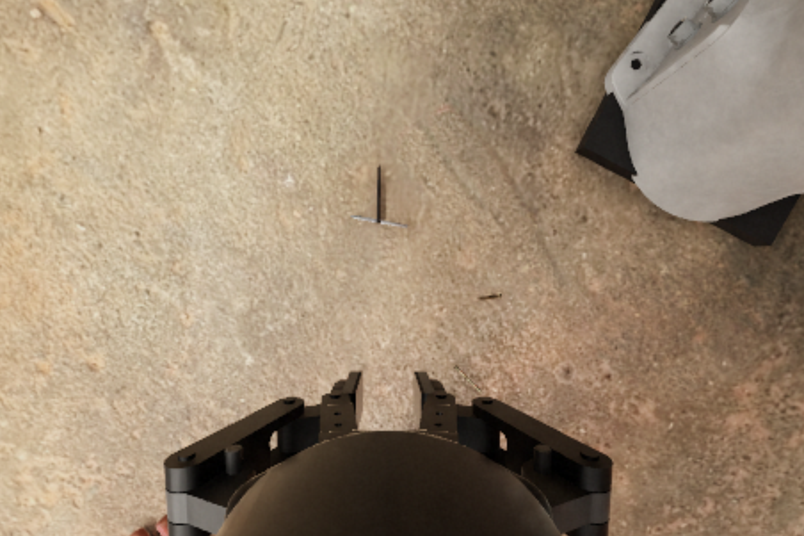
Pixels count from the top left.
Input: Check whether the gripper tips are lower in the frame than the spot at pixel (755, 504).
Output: no
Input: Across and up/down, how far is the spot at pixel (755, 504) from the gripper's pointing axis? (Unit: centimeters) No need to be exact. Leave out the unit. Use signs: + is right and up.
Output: [+33, -15]
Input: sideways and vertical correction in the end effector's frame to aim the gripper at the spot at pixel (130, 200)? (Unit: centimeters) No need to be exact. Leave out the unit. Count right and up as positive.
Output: [-21, +12]
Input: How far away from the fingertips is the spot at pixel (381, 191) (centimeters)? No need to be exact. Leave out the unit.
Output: 18
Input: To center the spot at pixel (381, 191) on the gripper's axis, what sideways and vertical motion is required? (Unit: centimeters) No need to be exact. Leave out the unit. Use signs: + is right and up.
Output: [-1, +13]
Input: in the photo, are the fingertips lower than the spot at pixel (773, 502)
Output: no
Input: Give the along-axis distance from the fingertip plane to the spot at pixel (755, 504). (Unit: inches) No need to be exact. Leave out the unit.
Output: 5
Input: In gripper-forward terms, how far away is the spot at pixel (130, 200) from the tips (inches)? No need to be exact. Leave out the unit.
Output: 5
